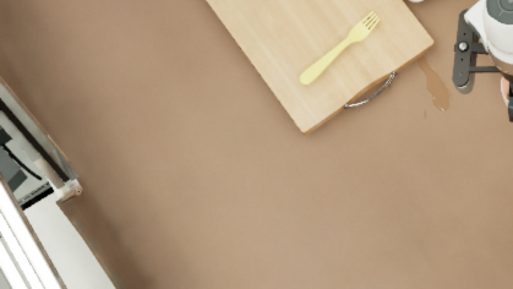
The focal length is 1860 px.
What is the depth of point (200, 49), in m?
3.03
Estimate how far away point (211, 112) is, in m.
2.99
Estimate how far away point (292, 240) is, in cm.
290.1
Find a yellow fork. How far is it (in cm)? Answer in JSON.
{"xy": [311, 71], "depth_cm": 297.1}
